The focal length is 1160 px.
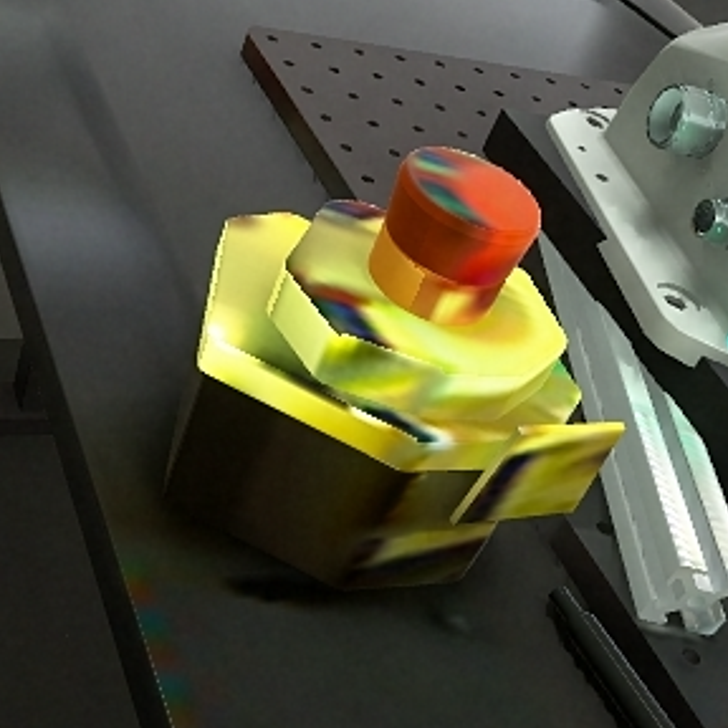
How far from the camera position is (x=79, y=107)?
0.50 meters

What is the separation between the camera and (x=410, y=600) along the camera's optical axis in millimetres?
345

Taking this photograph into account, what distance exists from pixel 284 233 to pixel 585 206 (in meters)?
0.15

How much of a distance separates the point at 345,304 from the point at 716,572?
142 mm

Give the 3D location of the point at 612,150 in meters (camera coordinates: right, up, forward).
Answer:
(0.101, 0.086, 0.488)

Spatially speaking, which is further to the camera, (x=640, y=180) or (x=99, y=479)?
(x=640, y=180)

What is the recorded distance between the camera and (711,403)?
389 mm

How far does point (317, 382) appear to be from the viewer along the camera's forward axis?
0.986 ft

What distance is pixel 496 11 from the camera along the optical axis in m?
0.80

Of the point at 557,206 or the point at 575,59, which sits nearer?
the point at 557,206

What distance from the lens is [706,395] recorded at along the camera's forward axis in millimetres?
391

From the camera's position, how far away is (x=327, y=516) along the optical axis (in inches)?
12.65

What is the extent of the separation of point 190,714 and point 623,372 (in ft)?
0.65

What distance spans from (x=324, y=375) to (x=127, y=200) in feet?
0.63

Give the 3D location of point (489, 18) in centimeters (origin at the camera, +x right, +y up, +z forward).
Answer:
(8.1, 22.4, 78.2)

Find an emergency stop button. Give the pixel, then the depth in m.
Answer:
(345, 433), 0.303 m

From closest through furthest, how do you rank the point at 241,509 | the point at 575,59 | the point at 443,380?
1. the point at 443,380
2. the point at 241,509
3. the point at 575,59

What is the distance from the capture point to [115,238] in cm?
43.6
